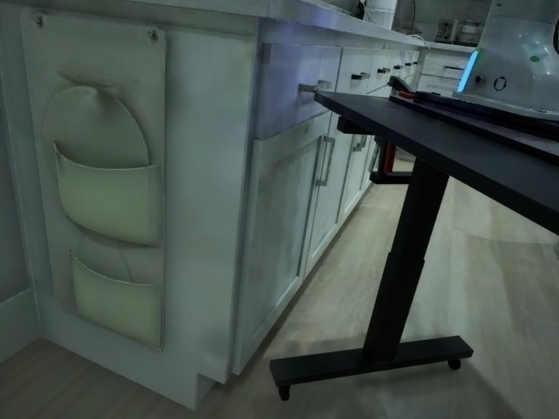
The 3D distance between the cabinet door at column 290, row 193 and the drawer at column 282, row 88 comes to 0.307 m.
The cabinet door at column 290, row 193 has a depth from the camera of 1.000 m.
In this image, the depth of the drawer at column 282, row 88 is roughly 0.756 m.
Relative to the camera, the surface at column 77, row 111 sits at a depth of 0.808 m.
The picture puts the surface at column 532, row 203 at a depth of 0.378 m.
